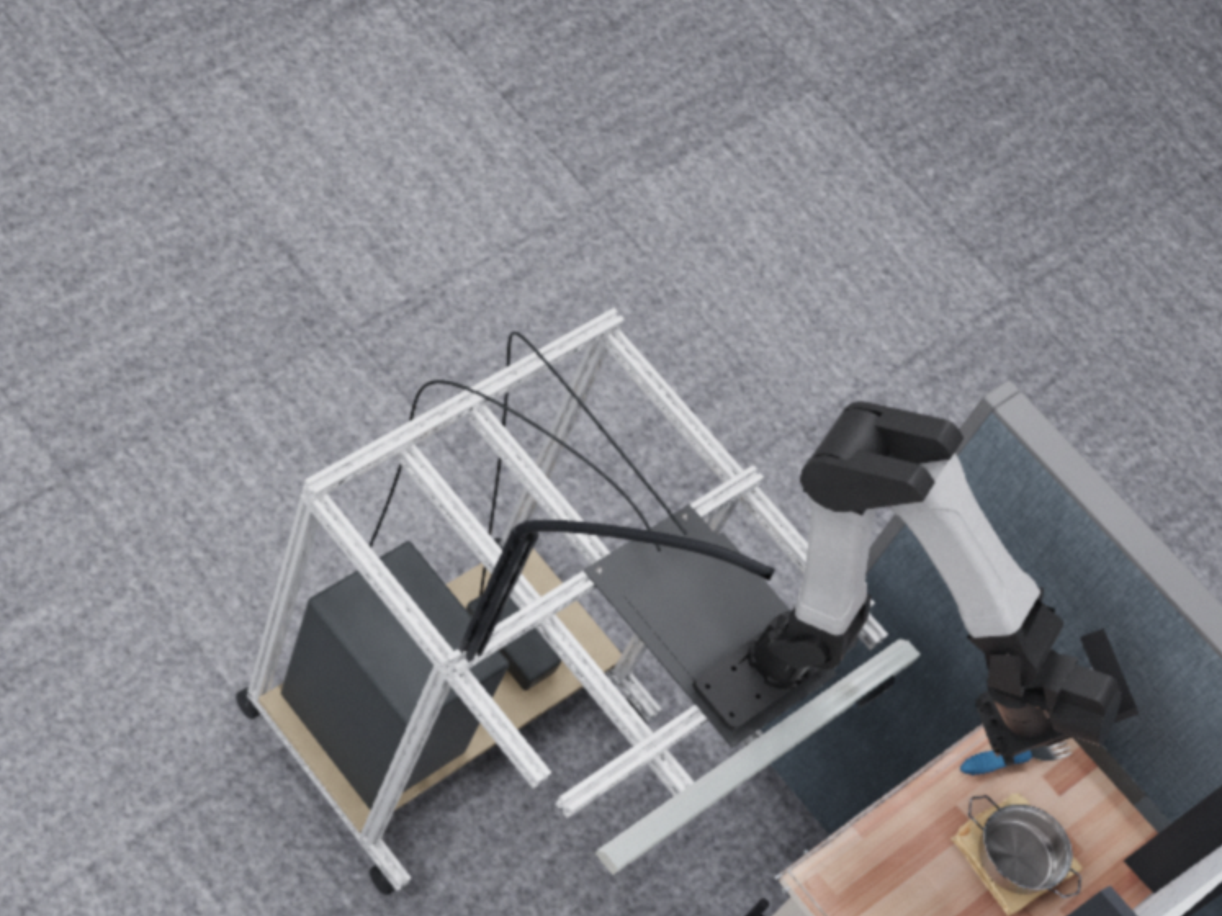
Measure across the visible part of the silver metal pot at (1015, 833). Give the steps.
True span ≈ 10.0 cm
Edges: (980, 857), (1068, 835)
Span in pixels = √((1068 − 980)² + (857 − 835)²) = 91 px
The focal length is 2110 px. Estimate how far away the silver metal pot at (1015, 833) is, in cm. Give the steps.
Depth = focal length × true span / span in pixels = 2110 × 10.0 / 91 = 231.9 cm
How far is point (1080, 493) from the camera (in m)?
2.218
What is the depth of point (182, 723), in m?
2.816
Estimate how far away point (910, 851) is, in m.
2.250
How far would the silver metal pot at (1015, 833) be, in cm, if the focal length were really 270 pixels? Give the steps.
Depth = focal length × true span / span in pixels = 270 × 10.0 / 91 = 29.7 cm
